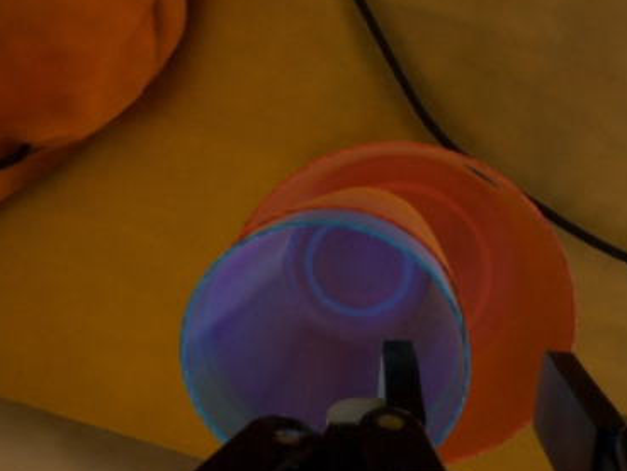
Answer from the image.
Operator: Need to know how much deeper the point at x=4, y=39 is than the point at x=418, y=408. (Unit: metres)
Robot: 0.077 m
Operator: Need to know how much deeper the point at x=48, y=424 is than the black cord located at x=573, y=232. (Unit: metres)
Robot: 0.124 m
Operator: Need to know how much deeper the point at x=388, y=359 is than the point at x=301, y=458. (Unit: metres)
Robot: 0.040 m
